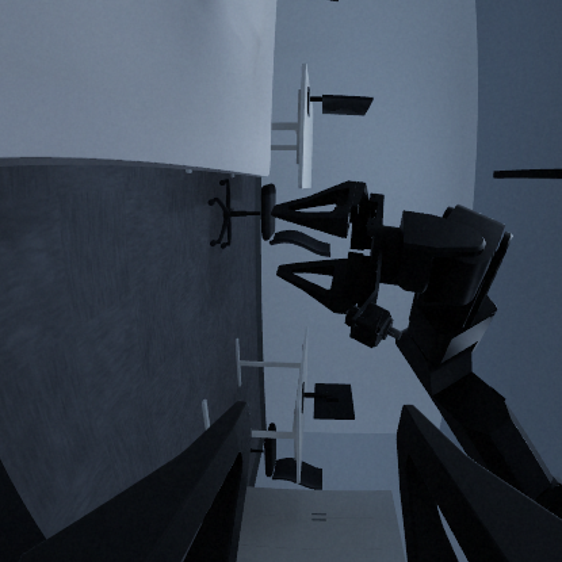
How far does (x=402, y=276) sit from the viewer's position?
13.00 inches

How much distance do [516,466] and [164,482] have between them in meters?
0.541

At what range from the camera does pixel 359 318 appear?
0.954 ft

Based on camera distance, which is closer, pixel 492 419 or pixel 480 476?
pixel 480 476

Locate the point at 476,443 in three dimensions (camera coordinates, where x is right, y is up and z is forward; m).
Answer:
(0.277, -0.229, 0.459)

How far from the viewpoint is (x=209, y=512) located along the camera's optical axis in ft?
0.276

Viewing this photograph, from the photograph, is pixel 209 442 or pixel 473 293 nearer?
pixel 209 442

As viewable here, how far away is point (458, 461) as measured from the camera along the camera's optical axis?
0.212 feet

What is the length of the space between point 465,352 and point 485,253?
0.278 meters

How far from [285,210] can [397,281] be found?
0.396 feet

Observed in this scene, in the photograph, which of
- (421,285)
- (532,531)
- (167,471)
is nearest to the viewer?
(532,531)

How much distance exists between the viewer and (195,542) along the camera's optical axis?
3.09 inches

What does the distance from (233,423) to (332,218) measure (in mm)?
246

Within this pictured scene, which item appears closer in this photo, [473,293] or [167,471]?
[167,471]

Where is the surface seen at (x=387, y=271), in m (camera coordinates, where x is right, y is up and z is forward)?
(0.097, 0.010, 0.339)

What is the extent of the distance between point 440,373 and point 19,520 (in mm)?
923

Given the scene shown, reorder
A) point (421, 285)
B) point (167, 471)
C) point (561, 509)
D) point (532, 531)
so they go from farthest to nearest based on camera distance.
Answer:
point (561, 509) > point (421, 285) > point (167, 471) > point (532, 531)

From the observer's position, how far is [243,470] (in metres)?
0.094

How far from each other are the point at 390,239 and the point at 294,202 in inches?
3.75

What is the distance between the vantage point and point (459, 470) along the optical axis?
0.061 meters

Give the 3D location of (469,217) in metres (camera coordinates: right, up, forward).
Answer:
(0.191, 0.070, 0.357)

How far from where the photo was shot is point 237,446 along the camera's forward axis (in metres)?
0.089

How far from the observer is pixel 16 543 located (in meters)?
0.559
